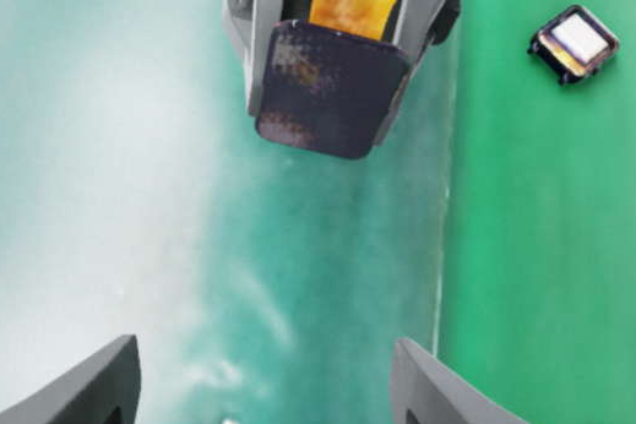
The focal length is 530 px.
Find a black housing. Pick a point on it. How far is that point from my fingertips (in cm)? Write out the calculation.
Where the fingertips would meet: pixel (266, 359), depth ≈ 11.5 cm
Black housing: pixel (585, 43), depth ≈ 30.4 cm
Forward = object depth − fingertip depth = 30.4 − 11.5 = 18.9 cm
Right of the fingertips ≈ 17.0 cm
Down from the fingertips ≈ -13.1 cm
Straight-line distance = √(forward² + right² + down²) = √(18.9² + 17.0² + (-13.1)²) = 28.6 cm
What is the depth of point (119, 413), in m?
0.100
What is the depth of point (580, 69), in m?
0.300
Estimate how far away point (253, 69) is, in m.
0.140
